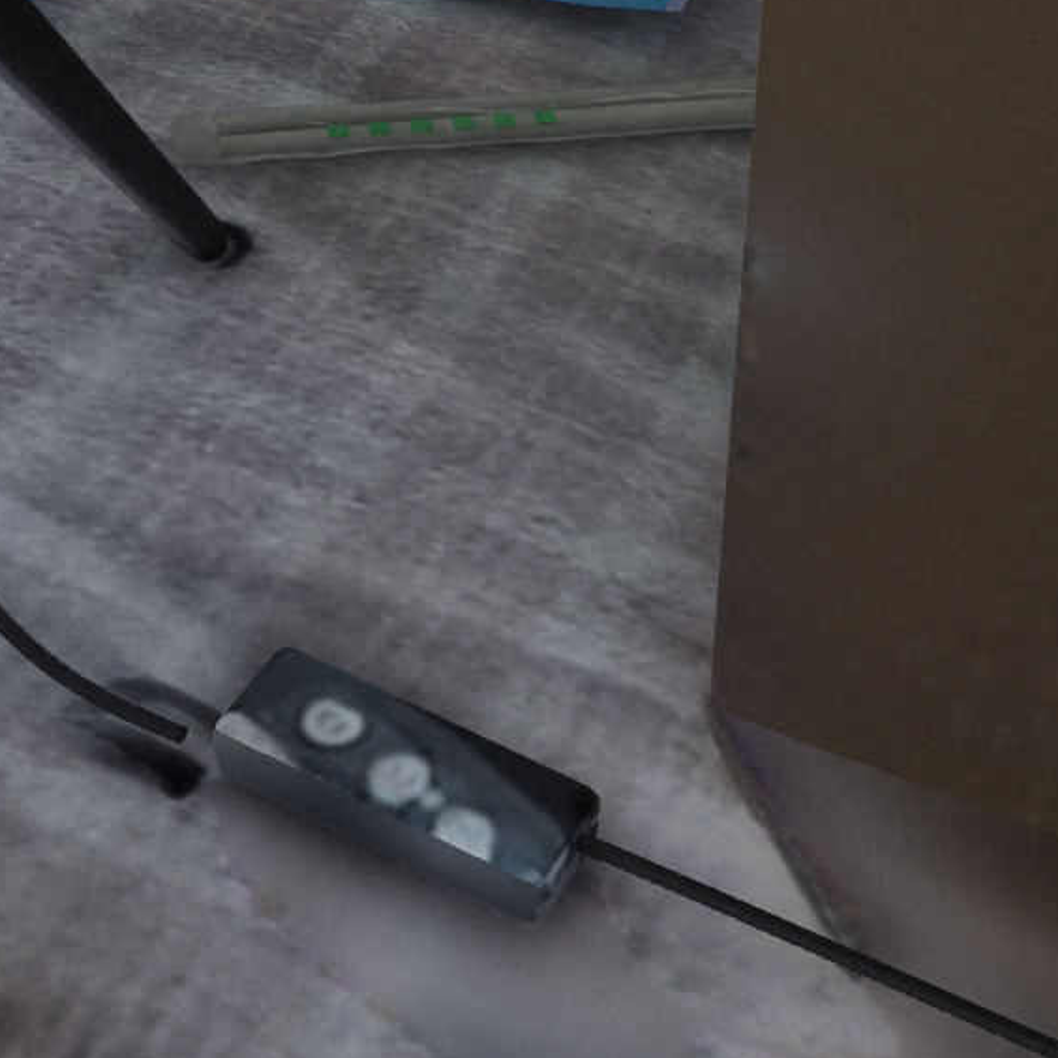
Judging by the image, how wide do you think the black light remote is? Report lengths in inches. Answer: I'd say 0.8 in.
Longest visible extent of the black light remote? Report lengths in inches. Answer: around 2.2 in
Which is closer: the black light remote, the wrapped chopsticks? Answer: The black light remote is nearer.
